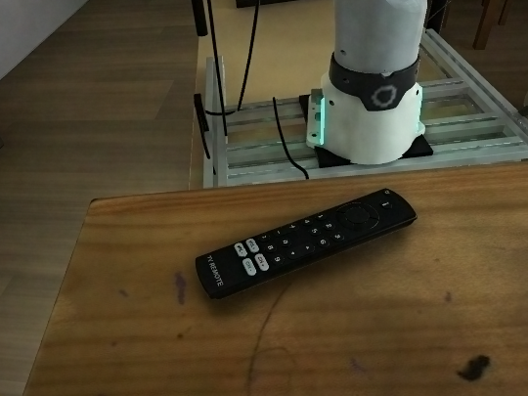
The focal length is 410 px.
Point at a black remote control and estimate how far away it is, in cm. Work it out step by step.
Position in the image: (243, 267)
Endpoints: (199, 281), (409, 204)
Apparent size = sqrt((409 - 199)^2 + (281 - 204)^2) = 224 px
Real size: about 15.7 cm
Depth = focal length * real size / apparent size = 410 * 15.7 / 224 = 28.7 cm
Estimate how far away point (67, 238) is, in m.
1.630
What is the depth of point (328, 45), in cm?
101.2
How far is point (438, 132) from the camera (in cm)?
65.0
